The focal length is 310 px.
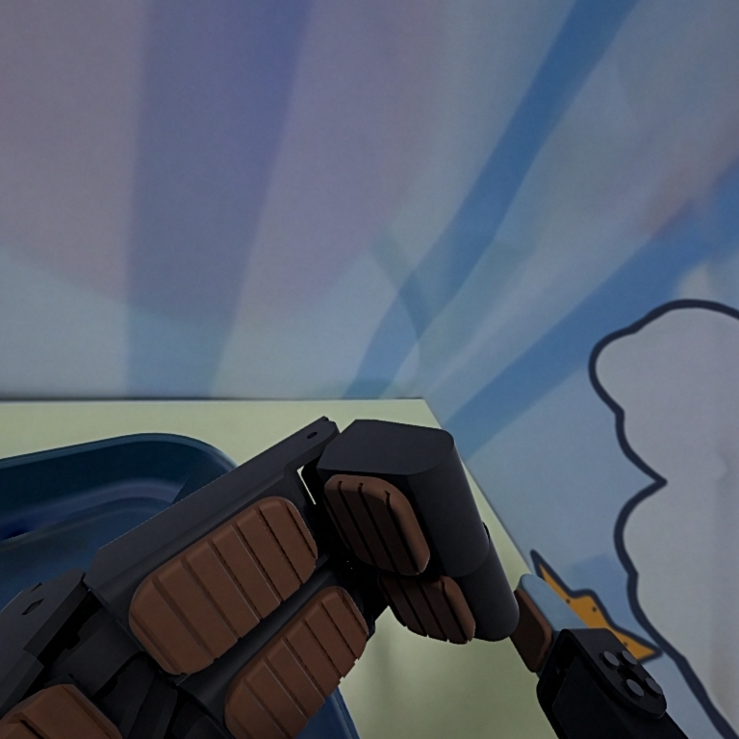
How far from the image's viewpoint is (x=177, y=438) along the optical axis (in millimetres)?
168

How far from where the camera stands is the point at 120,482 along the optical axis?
0.174 m

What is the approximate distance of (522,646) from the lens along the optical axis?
11.2 centimetres

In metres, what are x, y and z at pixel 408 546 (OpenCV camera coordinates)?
(0.006, 0.026, 0.045)

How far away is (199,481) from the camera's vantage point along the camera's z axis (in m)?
0.185

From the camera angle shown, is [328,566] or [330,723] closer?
[328,566]

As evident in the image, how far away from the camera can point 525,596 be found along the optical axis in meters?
0.117

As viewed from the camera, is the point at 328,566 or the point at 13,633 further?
the point at 328,566

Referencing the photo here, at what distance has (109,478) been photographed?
16.7cm

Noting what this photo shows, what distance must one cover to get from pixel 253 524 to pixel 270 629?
0.023 m

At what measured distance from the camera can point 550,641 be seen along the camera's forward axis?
4.11 inches

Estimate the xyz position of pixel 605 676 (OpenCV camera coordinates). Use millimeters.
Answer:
(67, 87, 88)

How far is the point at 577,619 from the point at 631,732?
32mm

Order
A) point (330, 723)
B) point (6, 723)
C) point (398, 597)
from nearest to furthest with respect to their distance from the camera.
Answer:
point (6, 723)
point (398, 597)
point (330, 723)

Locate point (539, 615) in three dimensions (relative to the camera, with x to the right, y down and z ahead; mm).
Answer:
(61, 88, 110)

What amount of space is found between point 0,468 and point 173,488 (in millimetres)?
78

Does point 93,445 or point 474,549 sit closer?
point 474,549

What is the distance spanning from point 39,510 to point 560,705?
0.768 ft

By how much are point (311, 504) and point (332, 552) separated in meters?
0.014

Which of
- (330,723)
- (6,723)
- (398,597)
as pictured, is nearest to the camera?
(6,723)

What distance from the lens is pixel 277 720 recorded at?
54 mm

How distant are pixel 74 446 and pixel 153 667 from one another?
13.4 cm

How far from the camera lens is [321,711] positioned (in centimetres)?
13.5
